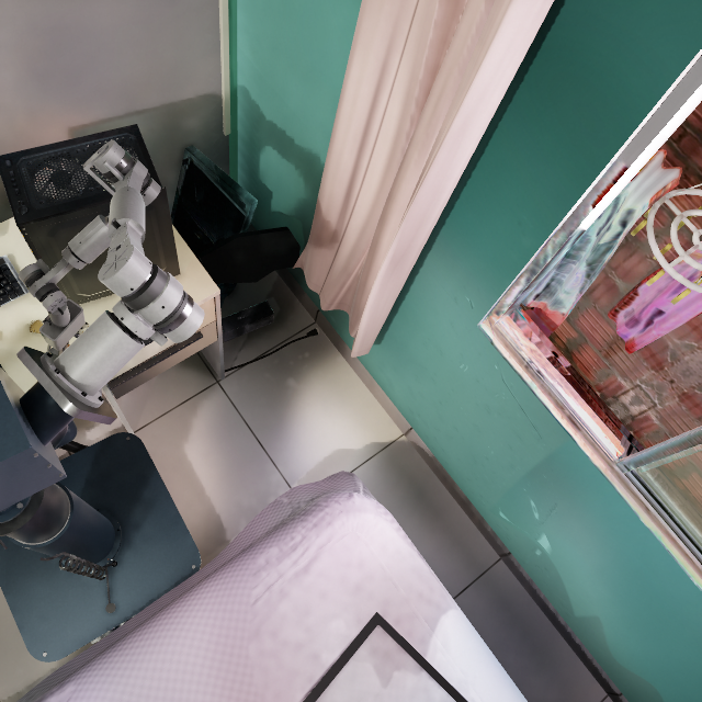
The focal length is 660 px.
3D dist the desk drawer located at (157, 364) to pixel (44, 609) (m): 0.77
depth at pixel (366, 577) (m): 1.67
camera distance the desk drawer located at (157, 364) minus pixel (684, 450) (m): 0.64
distance from pixel (240, 114) to pixel (178, 523) (m): 1.33
pixel (446, 446) distance to camera (m): 2.30
pixel (366, 577) → pixel (518, 546) length (m): 0.81
pixel (178, 523) observed depth (m): 2.06
